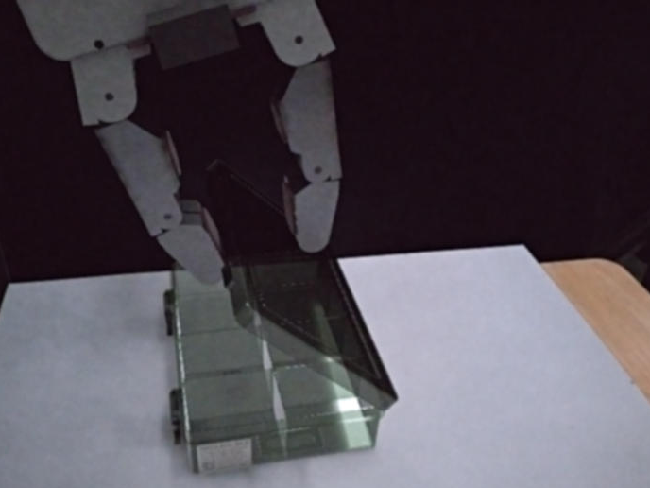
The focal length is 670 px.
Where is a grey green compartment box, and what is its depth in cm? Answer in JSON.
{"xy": [334, 396], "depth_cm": 49.3}
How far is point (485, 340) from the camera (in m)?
0.559
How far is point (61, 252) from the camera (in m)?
1.693
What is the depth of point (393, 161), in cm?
154.3
